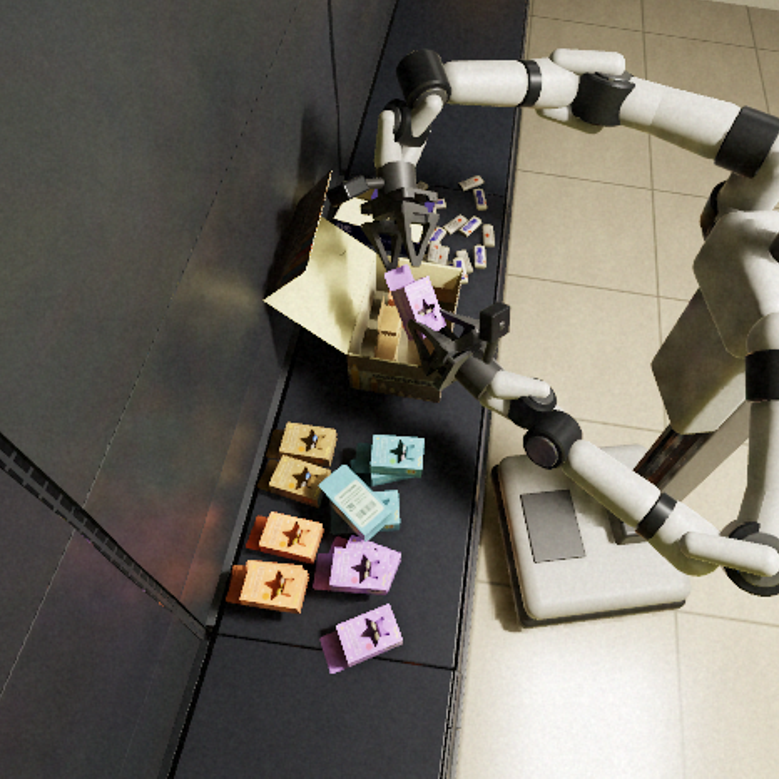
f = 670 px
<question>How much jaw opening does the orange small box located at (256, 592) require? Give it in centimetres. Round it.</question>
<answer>About 5 cm.</answer>
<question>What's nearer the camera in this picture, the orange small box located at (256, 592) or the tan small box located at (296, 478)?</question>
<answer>The orange small box.</answer>
